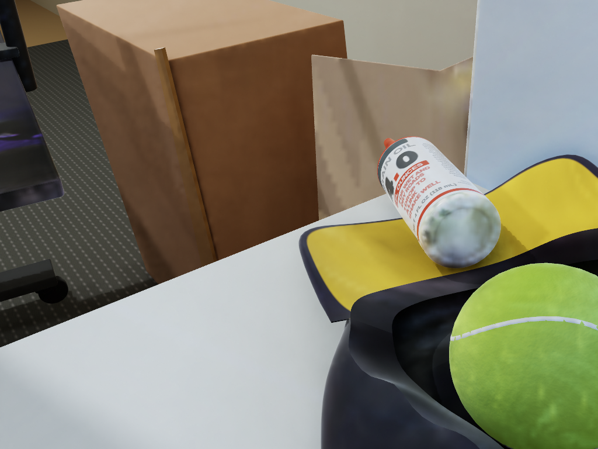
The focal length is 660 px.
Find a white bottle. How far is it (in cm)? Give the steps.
Position in the image: (421, 175)
Endpoints: (409, 229), (463, 174)
Size in pixels = √((463 − 409)² + (229 − 174)²) = 77 px
Physical size ≈ 4.0 cm
Distance from the camera = focal length × physical size / size in pixels = 660 × 4.0 / 77 = 34.3 cm
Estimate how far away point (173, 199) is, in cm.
125.2
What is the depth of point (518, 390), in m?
0.198
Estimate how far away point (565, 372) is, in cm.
19.2
